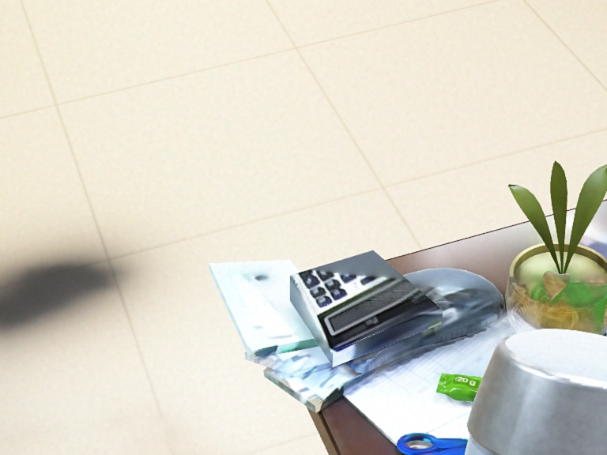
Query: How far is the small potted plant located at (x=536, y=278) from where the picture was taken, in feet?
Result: About 4.8 feet from the camera.
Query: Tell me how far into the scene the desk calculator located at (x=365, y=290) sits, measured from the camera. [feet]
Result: I'd estimate 4.7 feet.
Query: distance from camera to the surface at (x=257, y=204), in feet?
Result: 9.5 feet or so.
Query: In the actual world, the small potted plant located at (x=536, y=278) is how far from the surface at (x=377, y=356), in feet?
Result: Close to 0.6 feet.
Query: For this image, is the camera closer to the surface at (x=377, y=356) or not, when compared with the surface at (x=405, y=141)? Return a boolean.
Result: True
